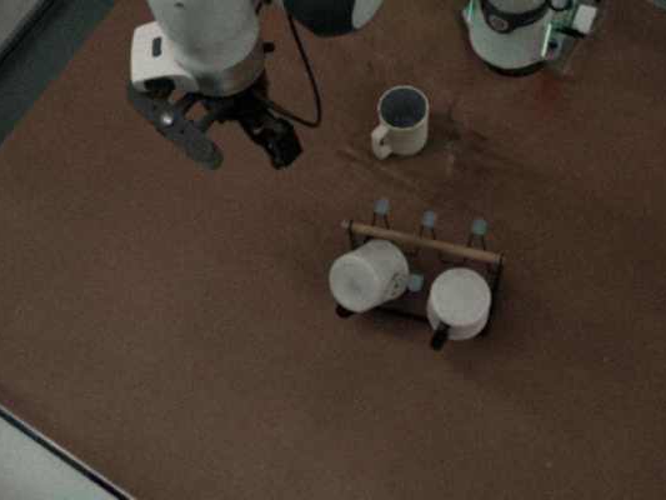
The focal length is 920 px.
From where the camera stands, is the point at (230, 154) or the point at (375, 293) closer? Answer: The point at (375, 293) is closest.
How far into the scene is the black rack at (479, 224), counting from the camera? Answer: It's about 135 cm away.
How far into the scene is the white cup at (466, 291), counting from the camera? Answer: Depth: 132 cm.
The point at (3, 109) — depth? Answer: Roughly 260 cm from the viewpoint.
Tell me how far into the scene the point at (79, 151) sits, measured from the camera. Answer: I'd say 165 cm.
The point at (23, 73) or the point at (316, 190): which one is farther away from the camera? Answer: The point at (23, 73) is further away.
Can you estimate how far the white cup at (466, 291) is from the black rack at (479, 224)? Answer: About 11 cm.
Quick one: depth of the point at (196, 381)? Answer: 147 cm from the camera.
